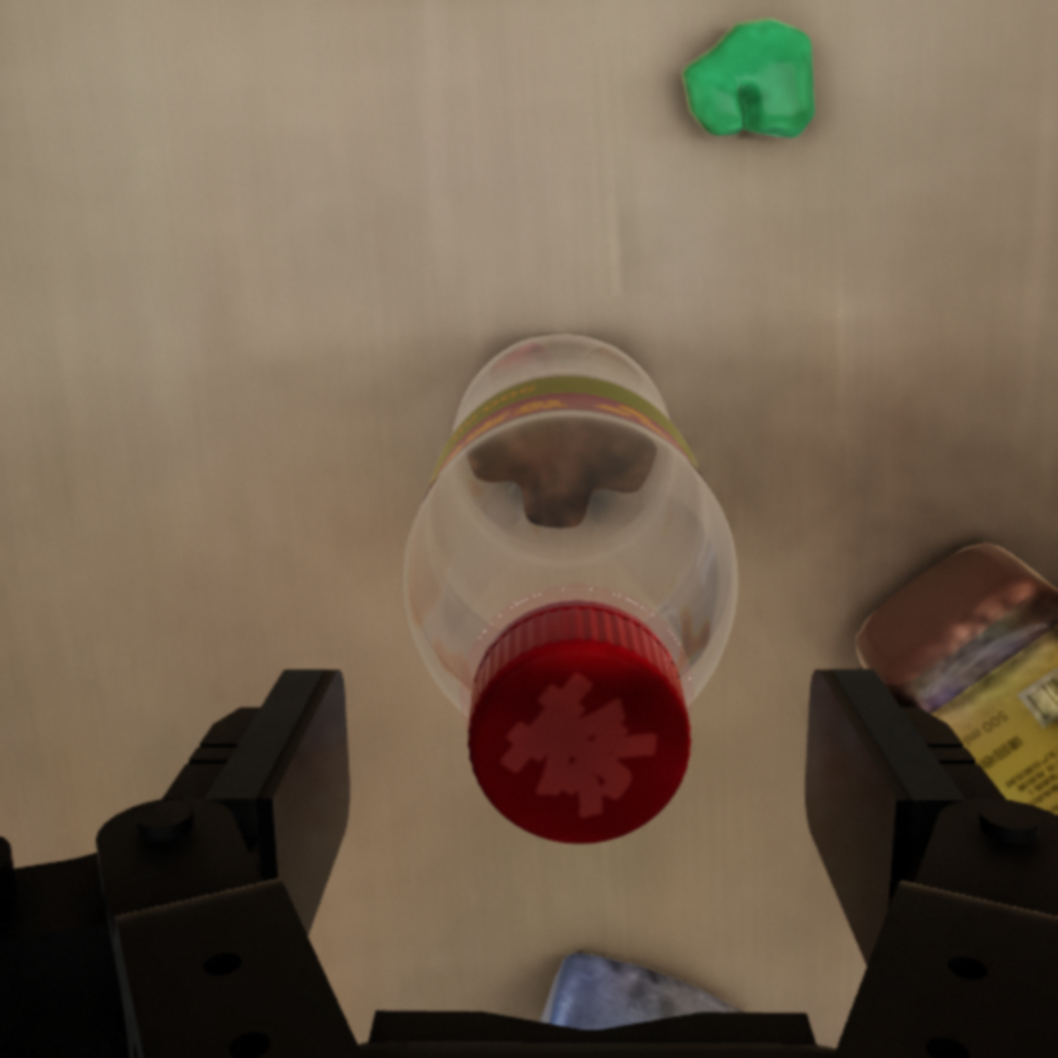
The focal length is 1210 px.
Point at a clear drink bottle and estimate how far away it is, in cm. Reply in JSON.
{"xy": [513, 536], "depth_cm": 18.8}
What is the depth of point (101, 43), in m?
0.354
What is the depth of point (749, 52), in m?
0.333
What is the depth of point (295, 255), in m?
0.369
